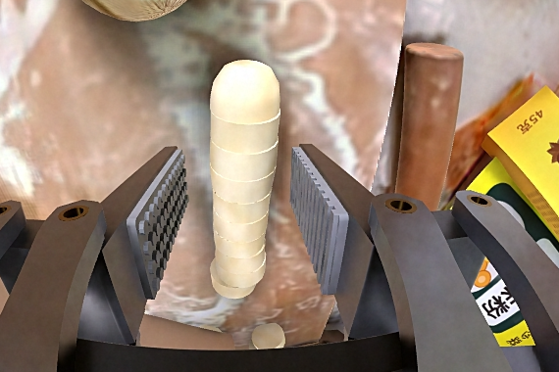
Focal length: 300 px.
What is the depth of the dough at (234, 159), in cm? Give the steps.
Actual size ≈ 2.4 cm
Endpoints: (210, 160), (276, 159)
Size in the image = √((276 - 210)² + (160 - 159)²) = 66 px
Distance from the camera = focal length · actual size / size in the image = 300 · 2.4 / 66 = 10.9 cm
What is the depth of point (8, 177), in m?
0.117
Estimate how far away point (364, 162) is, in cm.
13.7
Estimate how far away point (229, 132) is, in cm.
9.7
